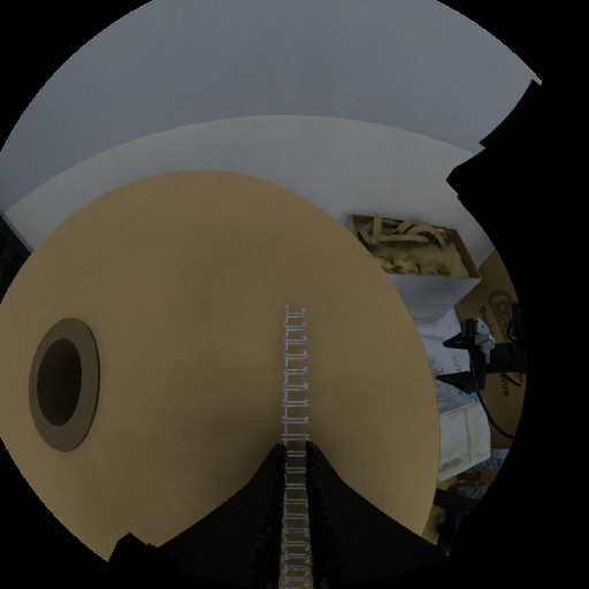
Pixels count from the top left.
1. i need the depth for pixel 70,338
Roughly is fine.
~11 centimetres
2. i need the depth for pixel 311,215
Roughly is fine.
~18 centimetres
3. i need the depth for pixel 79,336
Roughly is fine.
~11 centimetres
